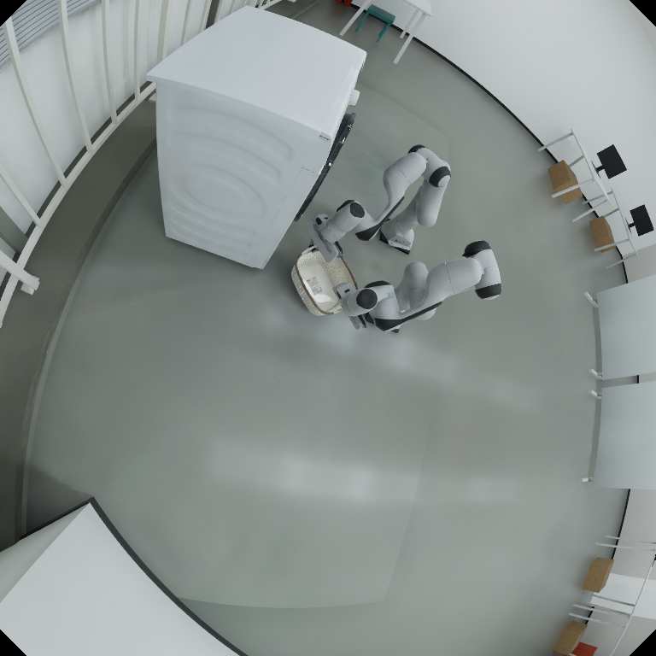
Query: What is the distance between the camera and the white washing machine @ x=234, y=150?
Result: 0.684 meters
Query: Does the spot at x=179, y=119 or the spot at x=220, y=537 sit farther from the camera?
Result: the spot at x=220, y=537
Query: Please estimate how far the white washing machine @ x=234, y=150 lies from the spot at x=281, y=518.
Result: 1.405 meters
Query: Give me the depth of the spot at x=281, y=518.
Result: 1.182 meters
Query: Which object has the greater depth, the spot at x=414, y=321 or the spot at x=90, y=448?
Result: the spot at x=414, y=321
